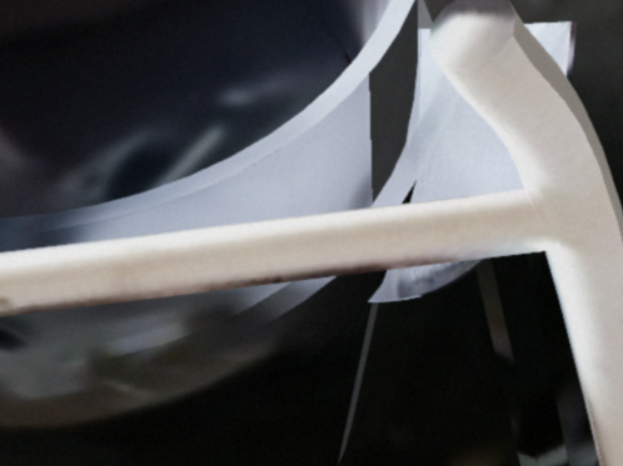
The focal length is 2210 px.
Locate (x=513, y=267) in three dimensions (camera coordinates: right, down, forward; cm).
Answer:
(8.2, 1.4, 90.2)

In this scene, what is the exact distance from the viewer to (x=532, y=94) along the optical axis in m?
0.592

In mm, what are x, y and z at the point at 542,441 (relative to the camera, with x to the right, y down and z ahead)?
(101, 91, 965)

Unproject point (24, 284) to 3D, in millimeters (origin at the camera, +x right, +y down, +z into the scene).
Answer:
(-83, 15, 638)

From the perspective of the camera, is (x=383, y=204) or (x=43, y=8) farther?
(x=43, y=8)

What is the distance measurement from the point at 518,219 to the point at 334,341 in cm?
22.2

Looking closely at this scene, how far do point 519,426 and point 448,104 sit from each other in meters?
0.194

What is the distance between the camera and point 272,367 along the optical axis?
31.54 inches

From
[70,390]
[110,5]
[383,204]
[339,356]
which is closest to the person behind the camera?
[70,390]

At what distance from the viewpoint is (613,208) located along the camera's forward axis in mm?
639

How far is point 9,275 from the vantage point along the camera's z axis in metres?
0.639

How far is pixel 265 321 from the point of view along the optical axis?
0.773 m

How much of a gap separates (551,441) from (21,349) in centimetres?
30.6

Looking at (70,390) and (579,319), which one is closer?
(579,319)

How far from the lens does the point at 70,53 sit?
912 millimetres

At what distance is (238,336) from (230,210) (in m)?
0.055

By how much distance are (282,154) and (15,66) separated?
209 millimetres

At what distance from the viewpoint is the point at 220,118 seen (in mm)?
883

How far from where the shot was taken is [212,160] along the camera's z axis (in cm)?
86.8

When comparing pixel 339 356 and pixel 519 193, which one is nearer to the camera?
pixel 519 193

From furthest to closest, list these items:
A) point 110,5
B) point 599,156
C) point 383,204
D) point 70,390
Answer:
1. point 110,5
2. point 383,204
3. point 70,390
4. point 599,156

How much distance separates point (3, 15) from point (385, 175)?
0.209m

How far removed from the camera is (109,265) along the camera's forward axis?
639 mm
